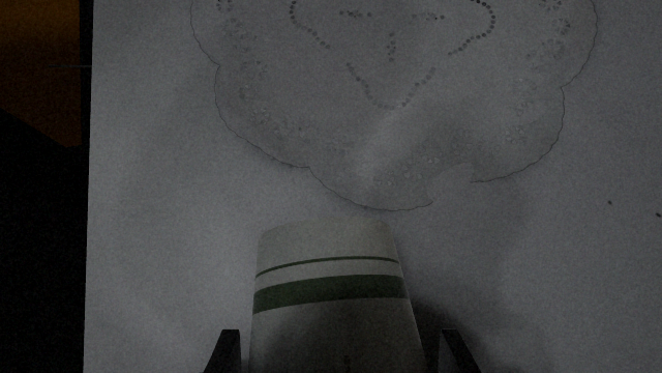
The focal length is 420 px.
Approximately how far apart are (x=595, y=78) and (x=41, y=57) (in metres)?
1.25

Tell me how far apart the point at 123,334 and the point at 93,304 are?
2.3cm

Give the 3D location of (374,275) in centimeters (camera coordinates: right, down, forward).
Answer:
(1.7, 3.4, 16.3)

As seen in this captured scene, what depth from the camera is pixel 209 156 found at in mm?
241

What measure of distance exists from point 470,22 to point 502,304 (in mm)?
170

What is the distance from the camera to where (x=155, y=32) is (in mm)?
263

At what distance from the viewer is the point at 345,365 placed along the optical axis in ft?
0.47

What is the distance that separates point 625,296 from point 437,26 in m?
0.19

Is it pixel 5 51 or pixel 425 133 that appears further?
pixel 5 51

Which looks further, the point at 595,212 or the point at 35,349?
the point at 35,349

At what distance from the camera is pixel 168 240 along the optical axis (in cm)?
22.9

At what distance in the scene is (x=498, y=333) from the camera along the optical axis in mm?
216

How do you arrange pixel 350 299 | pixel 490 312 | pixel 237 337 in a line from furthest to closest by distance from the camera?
pixel 490 312
pixel 237 337
pixel 350 299

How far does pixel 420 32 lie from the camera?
0.855ft

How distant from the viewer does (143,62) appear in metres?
0.26

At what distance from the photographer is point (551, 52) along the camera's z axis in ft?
0.85

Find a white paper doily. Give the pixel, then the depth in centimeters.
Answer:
(481, 82), 25.2 centimeters

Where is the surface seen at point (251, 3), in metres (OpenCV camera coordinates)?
(-0.050, -0.116, 0.267)
